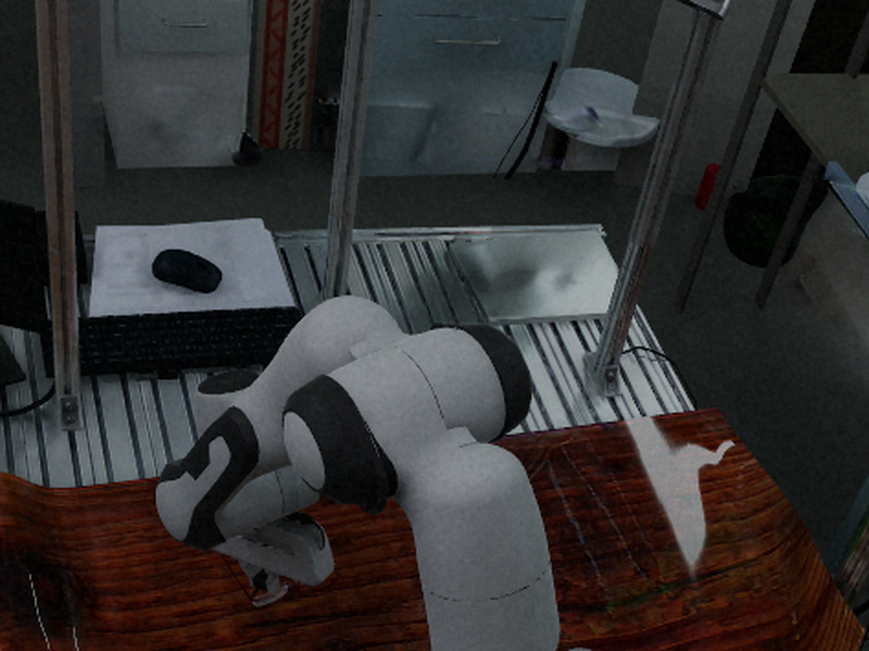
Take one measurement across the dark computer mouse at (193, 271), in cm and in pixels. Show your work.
Actual size ≈ 10.1 cm
Endpoints: (154, 260), (221, 280)
Size in the image = √((221 − 154)² + (280 − 260)²) = 70 px
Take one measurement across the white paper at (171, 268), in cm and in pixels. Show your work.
Actual size ≈ 28.0 cm
Endpoints: (93, 272), (280, 263)
Size in the image = √((280 − 93)² + (272 − 263)²) = 187 px
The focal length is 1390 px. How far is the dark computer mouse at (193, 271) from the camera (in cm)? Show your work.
Depth = focal length × actual size / size in the image = 1390 × 10.1 / 70 = 200.6 cm
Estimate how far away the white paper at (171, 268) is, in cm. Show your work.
Depth = focal length × actual size / size in the image = 1390 × 28.0 / 187 = 208.1 cm
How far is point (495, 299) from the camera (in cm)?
225.8
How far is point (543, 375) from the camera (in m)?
2.18
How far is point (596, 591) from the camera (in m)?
1.90
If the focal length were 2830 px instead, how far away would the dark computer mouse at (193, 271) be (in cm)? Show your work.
Depth = focal length × actual size / size in the image = 2830 × 10.1 / 70 = 408.3 cm
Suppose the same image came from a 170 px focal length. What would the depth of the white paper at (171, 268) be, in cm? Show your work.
Depth = focal length × actual size / size in the image = 170 × 28.0 / 187 = 25.5 cm
